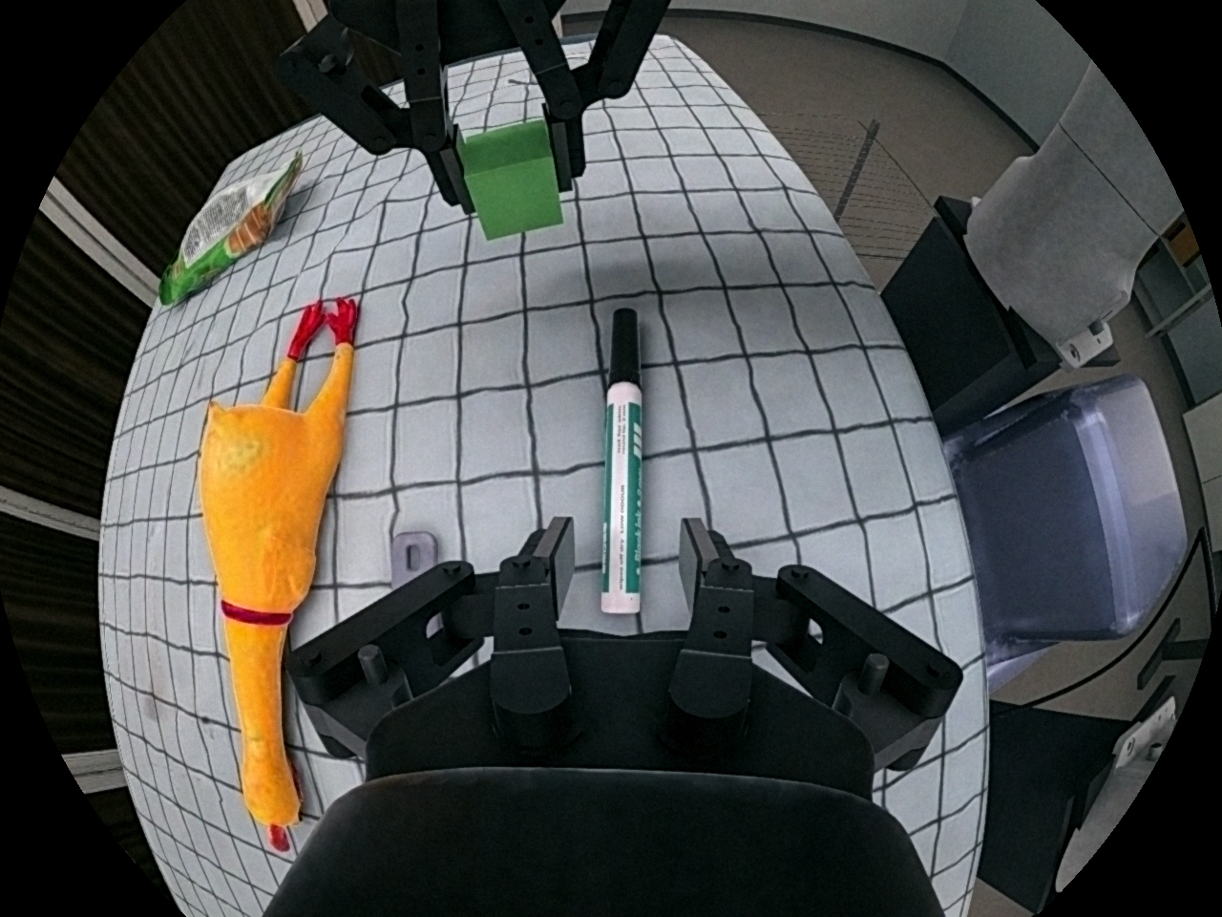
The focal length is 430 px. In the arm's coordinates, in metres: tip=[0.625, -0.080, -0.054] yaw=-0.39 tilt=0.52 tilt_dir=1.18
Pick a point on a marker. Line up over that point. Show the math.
Marker: at (624, 418)
Going straight down, the gripper lands at: (627, 553)
Gap right in the image ≈ -0.002 m
Gap up in the image ≈ 0.058 m
Image right, in the arm's axes = (cos(yaw), sin(yaw)) = (cos(-0.39), sin(-0.39)) = (0.925, -0.380)
Image up, in the arm's axes = (-sin(yaw), cos(yaw)) = (0.380, 0.925)
Move = gap right × image right + gap up × image up = -0.002 × (0.925, -0.380) + 0.058 × (0.380, 0.925) = (0.020, 0.054) m
Target = tip + move = (0.625, -0.080) + (0.020, 0.054) = (0.645, -0.026) m
Distance to move = √(0.020² + 0.054²) = 0.058 m
Lined up to begin with (within 0.02 m)? 0.058 ≥ 0.02, so no
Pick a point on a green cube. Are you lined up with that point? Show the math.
Green cube: at (503, 157)
Going straight down, the gripper lands at: (627, 553)
Gap right in the image ≈ -0.048 m
Gap up in the image ≈ 0.135 m
Image right, in the arm's axes = (cos(yaw), sin(yaw)) = (cos(-0.39), sin(-0.39)) = (0.925, -0.380)
Image up, in the arm's axes = (-sin(yaw), cos(yaw)) = (0.380, 0.925)
Move = gap right × image right + gap up × image up = -0.048 × (0.925, -0.380) + 0.135 × (0.380, 0.925) = (0.007, 0.143) m
Target = tip + move = (0.625, -0.080) + (0.007, 0.143) = (0.632, 0.063) m
Distance to move = √(0.007² + 0.143²) = 0.143 m
Lined up (within 0.02 m)? 0.143 ≥ 0.02, so no
